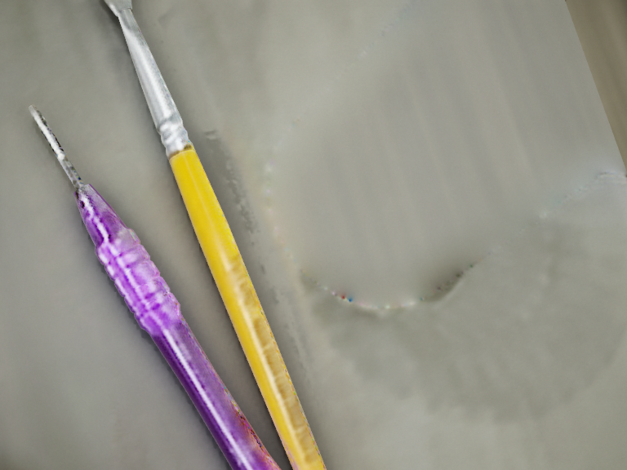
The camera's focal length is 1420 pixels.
Q1. What depth does the camera see the yellow paintbrush seen at (271,358) at? Round it. Reply in plain English.
A1. Roughly 13in.

Q2. Estimate the camera's range to the surface at (142,310). Round it. Reply in plain English.
A2. Roughly 13in.

Q3. Checking: how far is the yellow paintbrush seen at (271,358) from the surface at (166,349)? Round it. Reply in plain English.
A3. approx 1in

Q4. What is the depth value of the surface at (166,349)? Round it. Reply in plain English.
A4. Maybe 13in.

